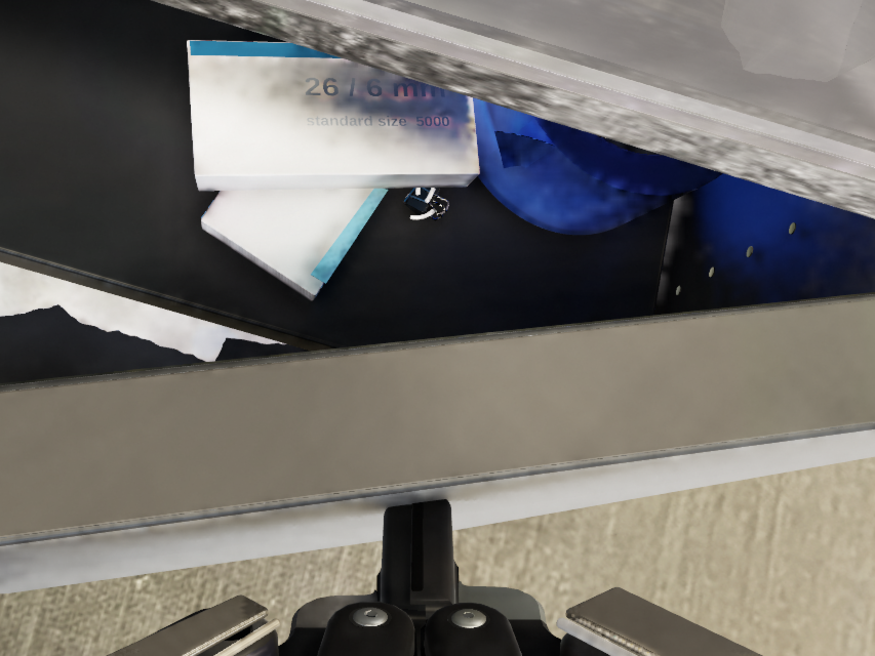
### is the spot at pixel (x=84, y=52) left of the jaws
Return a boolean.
True

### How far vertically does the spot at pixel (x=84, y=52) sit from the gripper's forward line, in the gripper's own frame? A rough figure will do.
0.06 m up

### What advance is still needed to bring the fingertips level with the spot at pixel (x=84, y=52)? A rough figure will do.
0.33 m

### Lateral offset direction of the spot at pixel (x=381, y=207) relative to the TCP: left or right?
Left

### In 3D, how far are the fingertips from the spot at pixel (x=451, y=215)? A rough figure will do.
0.33 m

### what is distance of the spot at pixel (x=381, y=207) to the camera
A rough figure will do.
0.53 m

